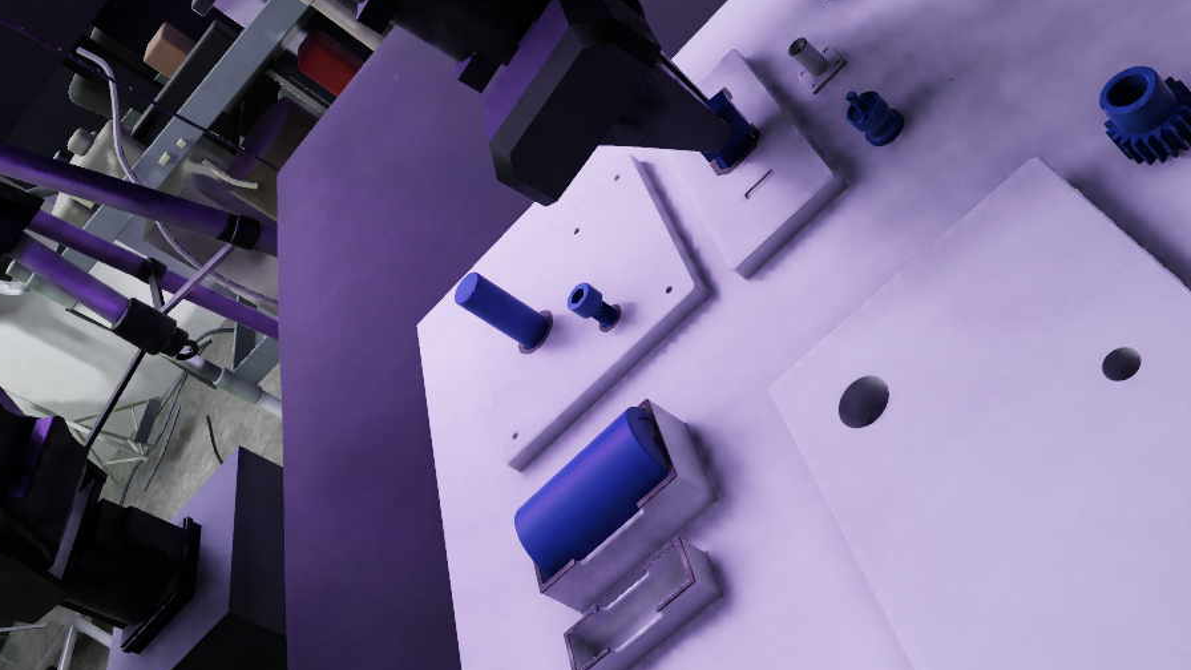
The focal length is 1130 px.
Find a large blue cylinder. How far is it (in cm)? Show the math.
Location: (578, 487)
Endpoints: (529, 555), (656, 438)
Size in the image = √((656 − 529)² + (555 − 438)²) = 173 px
Physical size ≈ 5.9 cm
Distance from the camera = focal length × physical size / size in the image = 1130 × 5.9 / 173 = 38.5 cm
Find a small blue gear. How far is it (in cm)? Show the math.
Location: (1143, 103)
Endpoints: (1145, 66), (1145, 160)
Size in the image = 160 − 66 = 94 px
Physical size ≈ 2.6 cm
Distance from the camera = focal length × physical size / size in the image = 1130 × 2.6 / 94 = 31.3 cm
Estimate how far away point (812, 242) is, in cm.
40.2
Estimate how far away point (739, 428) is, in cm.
38.3
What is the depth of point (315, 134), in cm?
97.4
